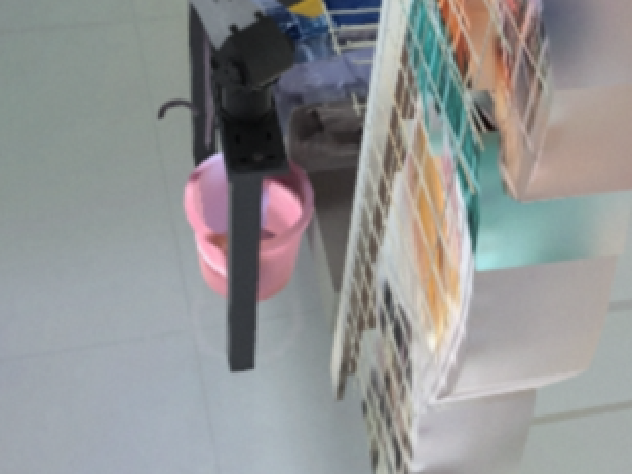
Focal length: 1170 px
Seen from the camera, of the point at [239, 165] and the point at [288, 91] the further one is the point at [288, 91].
The scene depth at the point at [331, 50] is 7.3 feet.
The point at [210, 181] and the point at [243, 85] differ in depth, and the closer of them is the point at [243, 85].
The segment joining the point at [331, 50] and the point at [364, 7] has a length of 0.4 feet.
From the lens, the point at [364, 7] is about 7.4 feet away.
The estimated distance from the point at [210, 181] to the point at [243, 85] is 2.2 feet.
The point at [288, 91] and the point at [280, 216] are 0.8 feet apart.
